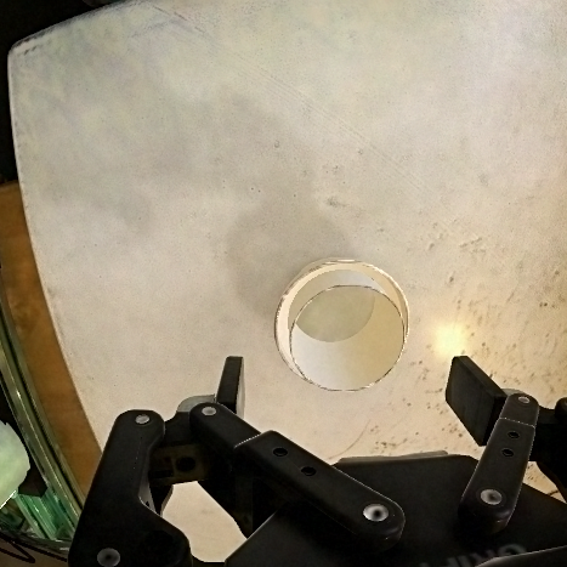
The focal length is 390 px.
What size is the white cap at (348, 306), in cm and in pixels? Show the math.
Real size ≈ 7.0 cm
Opposite edges: (317, 385), (366, 262)
Apparent size = √((366 − 317)² + (385 − 262)²) = 132 px
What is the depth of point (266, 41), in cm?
20.2
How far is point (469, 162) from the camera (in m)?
0.225
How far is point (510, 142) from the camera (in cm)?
22.0
